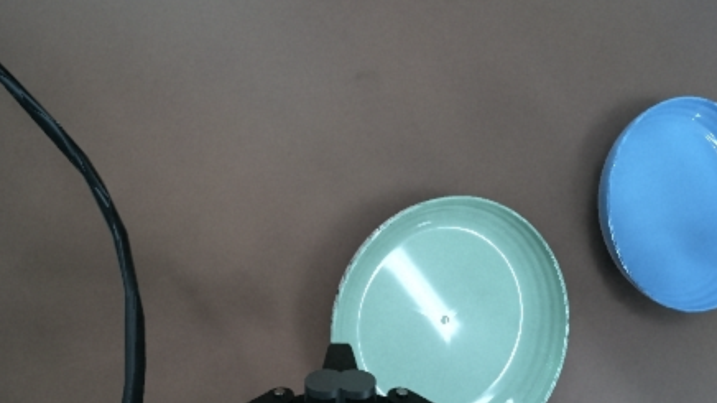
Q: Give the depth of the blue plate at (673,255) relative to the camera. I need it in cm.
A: 34.9 cm
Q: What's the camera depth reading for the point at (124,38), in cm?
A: 22.7 cm
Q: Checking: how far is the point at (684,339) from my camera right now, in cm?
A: 35.7 cm
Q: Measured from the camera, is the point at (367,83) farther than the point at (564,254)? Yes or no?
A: no
